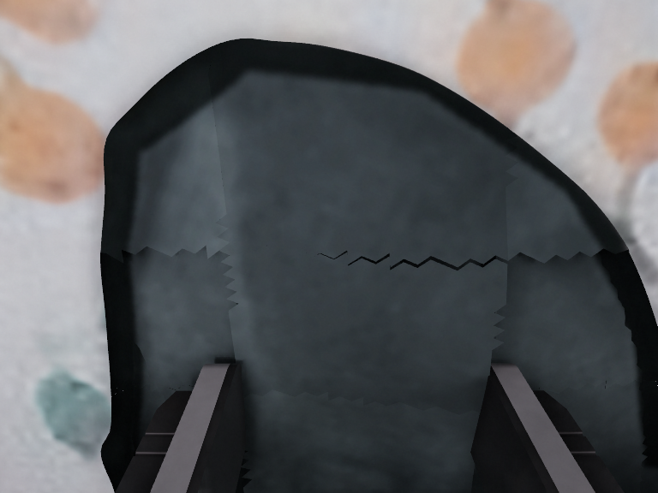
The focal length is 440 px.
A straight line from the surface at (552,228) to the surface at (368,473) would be 7.0 cm long.
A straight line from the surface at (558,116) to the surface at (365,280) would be 4.8 cm long.
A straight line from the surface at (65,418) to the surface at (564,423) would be 10.7 cm long.
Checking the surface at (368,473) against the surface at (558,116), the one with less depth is the surface at (558,116).
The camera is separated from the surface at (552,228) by 7.6 cm.
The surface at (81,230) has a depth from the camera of 8.7 cm.
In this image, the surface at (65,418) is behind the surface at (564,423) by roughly 2.5 cm.
